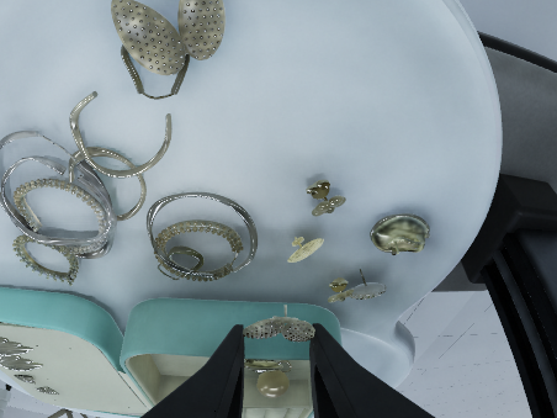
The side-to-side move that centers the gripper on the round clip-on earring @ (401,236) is 5cm to the right.
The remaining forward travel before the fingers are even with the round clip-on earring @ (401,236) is 2cm.
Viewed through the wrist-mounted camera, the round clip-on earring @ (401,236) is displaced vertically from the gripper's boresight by 3cm up.
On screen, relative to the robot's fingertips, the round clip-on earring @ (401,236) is higher.
